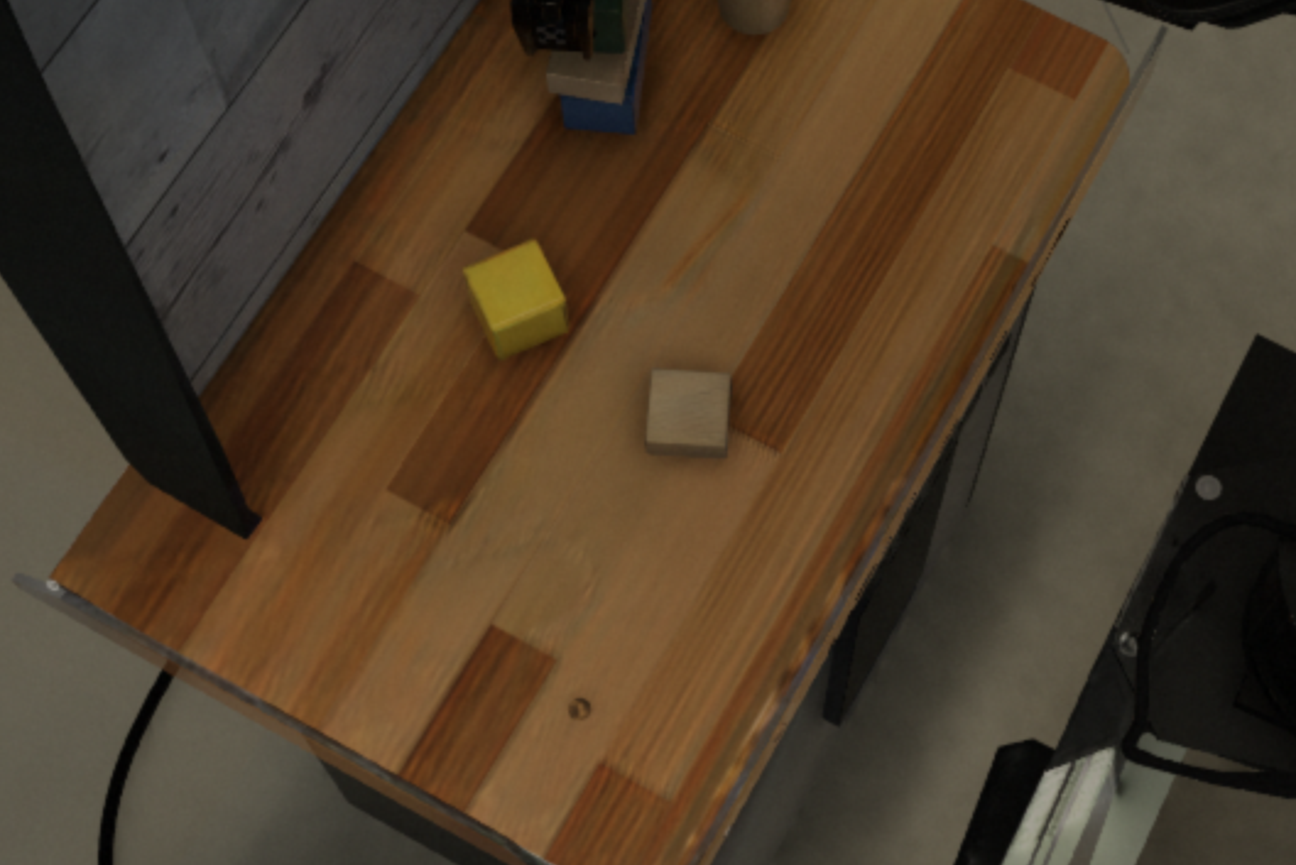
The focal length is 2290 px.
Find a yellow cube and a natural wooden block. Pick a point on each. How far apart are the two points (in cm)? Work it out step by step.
Yellow cube: pixel (527, 317), depth: about 85.0 cm
Natural wooden block: pixel (694, 415), depth: about 85.2 cm
Gap in the image plane: about 7.2 cm
Depth gap = 85.2 - 85.0 = 0.2 cm
Straight-line distance = sqrt(gap in the image plane^2 + depth gap^2) = sqrt(7.2^2 + 0.2^2) = 7.2 cm
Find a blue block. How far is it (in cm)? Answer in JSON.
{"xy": [623, 123], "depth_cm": 90.1}
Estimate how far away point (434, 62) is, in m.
0.921
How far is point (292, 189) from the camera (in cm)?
85.3
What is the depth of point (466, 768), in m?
0.816
